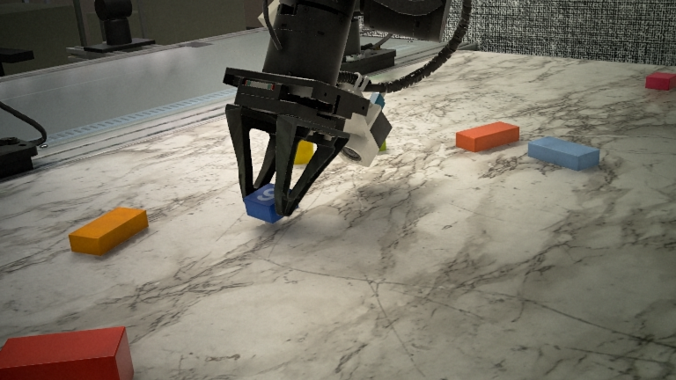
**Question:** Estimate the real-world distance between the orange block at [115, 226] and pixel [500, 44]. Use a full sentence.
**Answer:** The distance from the orange block at [115, 226] to pixel [500, 44] is 907 mm.

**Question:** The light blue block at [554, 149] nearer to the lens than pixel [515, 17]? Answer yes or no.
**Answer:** yes

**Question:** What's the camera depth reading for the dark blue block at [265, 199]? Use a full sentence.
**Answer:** From where the picture was taken, the dark blue block at [265, 199] is about 540 mm away.

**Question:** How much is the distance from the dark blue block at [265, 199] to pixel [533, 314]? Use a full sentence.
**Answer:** A string stretched from the dark blue block at [265, 199] to pixel [533, 314] would measure 222 mm.

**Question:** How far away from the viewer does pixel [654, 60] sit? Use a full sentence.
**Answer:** Pixel [654, 60] lies at roughly 1100 mm from the camera.

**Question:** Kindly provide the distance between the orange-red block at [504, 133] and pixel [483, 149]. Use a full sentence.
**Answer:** A string stretched from the orange-red block at [504, 133] to pixel [483, 149] would measure 30 mm.

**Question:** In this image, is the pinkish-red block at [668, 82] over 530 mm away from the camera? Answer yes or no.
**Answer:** yes

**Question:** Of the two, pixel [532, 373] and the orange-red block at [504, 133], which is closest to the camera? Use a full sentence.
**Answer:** Of pixel [532, 373] and the orange-red block at [504, 133], the one in front from the camera's view is pixel [532, 373].

